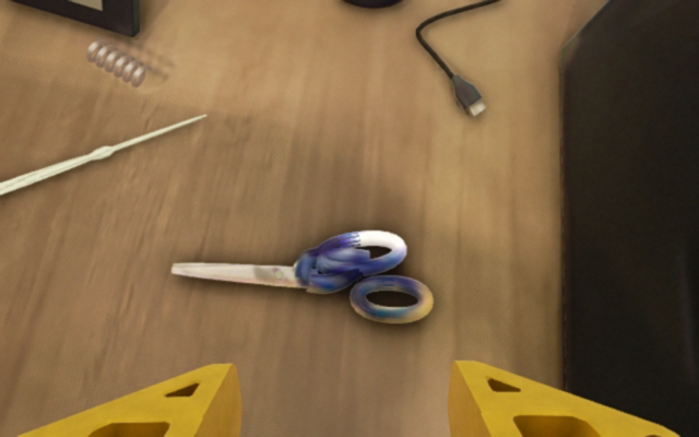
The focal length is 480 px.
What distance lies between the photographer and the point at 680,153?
8.74 inches

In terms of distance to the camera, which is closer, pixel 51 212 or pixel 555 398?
pixel 555 398

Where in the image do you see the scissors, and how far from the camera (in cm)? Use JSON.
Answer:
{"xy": [328, 256], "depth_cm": 25.3}

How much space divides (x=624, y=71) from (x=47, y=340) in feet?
1.086

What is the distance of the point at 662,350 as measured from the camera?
0.681 ft

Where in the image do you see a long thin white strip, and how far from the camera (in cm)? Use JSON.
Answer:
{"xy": [46, 172], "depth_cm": 24.3}

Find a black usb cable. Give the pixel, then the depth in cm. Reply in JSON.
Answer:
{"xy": [473, 101], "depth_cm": 30.8}

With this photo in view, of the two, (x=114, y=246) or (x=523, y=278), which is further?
(x=523, y=278)

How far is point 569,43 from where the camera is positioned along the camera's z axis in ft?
1.112

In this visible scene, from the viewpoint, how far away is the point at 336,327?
0.250 metres

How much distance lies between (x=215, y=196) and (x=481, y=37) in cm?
21.8

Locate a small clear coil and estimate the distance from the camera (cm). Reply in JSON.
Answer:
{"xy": [111, 56], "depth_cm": 26.0}

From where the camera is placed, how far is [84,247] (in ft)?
0.780

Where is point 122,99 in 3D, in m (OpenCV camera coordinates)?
(-0.127, -0.066, 0.269)

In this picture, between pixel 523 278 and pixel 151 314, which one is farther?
pixel 523 278

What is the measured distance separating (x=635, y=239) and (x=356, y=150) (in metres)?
0.155

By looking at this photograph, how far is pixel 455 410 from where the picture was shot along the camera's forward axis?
90 mm

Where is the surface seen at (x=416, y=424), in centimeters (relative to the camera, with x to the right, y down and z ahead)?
(3.4, 10.4, 24.2)

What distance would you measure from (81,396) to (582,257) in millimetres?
265

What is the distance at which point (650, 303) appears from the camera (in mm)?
219

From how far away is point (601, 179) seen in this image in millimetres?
272
